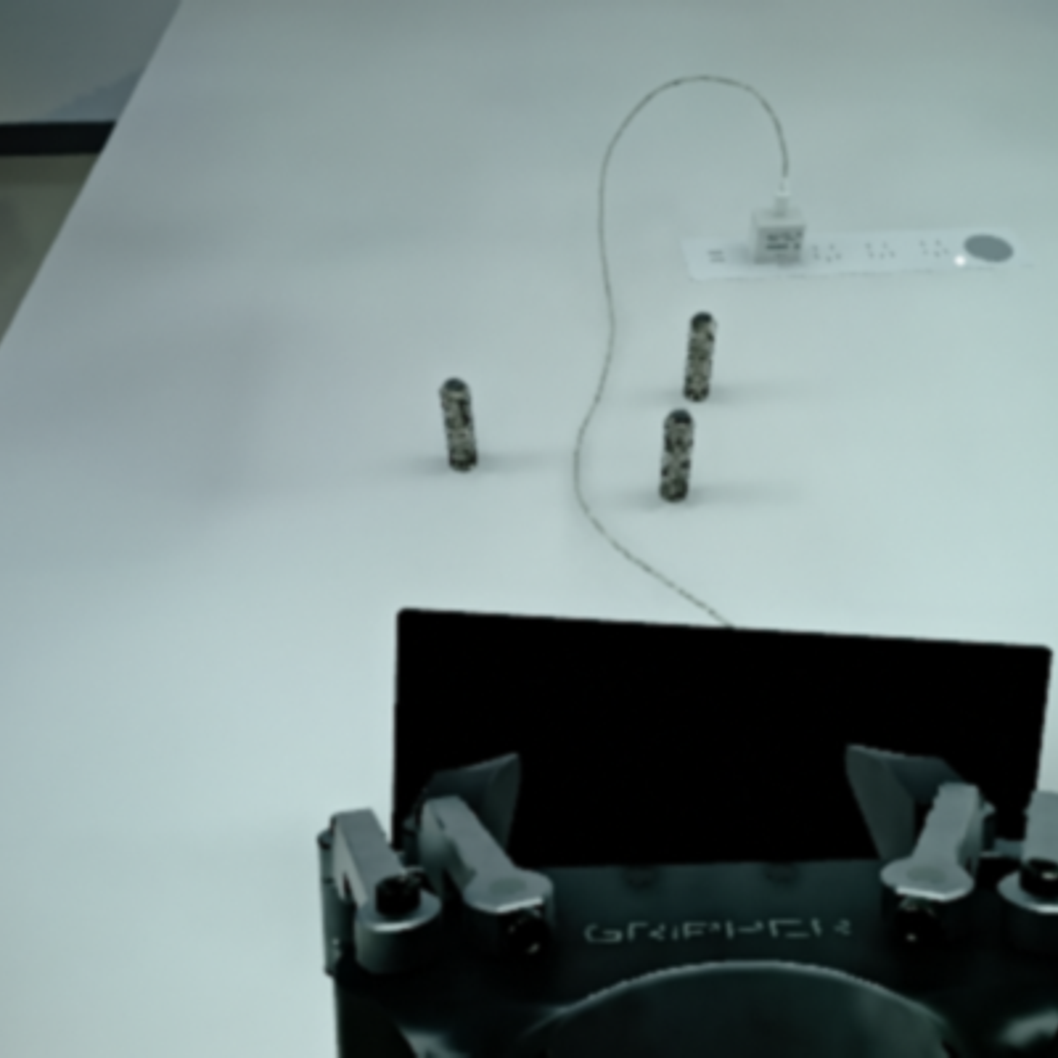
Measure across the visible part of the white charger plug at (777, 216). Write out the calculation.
Physical size ≈ 5.0 cm
Opposite edges: (777, 190), (777, 261)
Size in the image = 261 - 190 = 71 px
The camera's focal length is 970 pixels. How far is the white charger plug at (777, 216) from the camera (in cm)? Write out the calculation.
Distance = focal length * physical size / size in the image = 970 * 5.0 / 71 = 68.3 cm
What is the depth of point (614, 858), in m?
0.346
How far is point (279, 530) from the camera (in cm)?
52.1
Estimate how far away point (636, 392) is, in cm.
61.1
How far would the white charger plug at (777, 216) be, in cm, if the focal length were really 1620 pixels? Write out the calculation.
Distance = focal length * physical size / size in the image = 1620 * 5.0 / 71 = 114.1 cm
